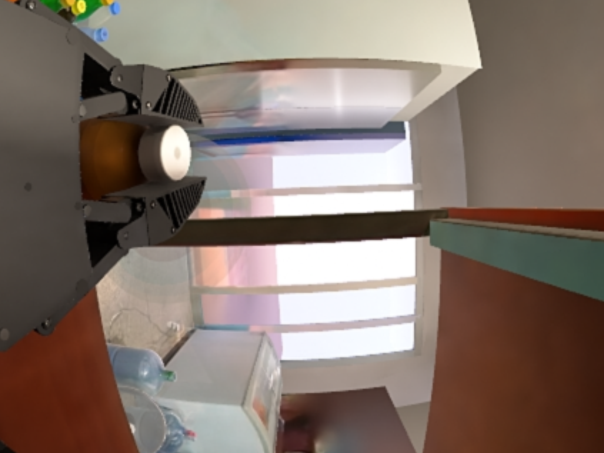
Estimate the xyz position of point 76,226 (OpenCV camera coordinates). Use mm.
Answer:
(-64, 2, 75)

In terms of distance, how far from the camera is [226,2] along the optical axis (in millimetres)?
1012

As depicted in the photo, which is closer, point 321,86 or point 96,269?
point 96,269

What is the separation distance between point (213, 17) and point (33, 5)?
1.257 metres

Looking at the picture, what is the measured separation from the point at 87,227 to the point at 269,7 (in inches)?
48.75

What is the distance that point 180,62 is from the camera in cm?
104.0

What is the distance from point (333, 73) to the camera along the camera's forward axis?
109.5 cm

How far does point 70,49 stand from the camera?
60 mm

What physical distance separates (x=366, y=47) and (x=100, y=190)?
3.767 feet

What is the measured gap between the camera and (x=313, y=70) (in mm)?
1065

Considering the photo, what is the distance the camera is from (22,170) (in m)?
0.054

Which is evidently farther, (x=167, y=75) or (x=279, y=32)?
(x=279, y=32)

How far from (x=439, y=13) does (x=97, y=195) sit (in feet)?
4.565

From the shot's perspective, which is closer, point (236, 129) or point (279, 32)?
point (279, 32)

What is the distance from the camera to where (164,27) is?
1023 millimetres

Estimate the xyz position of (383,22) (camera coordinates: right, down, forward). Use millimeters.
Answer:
(311, -792, 1019)

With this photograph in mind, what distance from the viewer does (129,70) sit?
0.103 metres
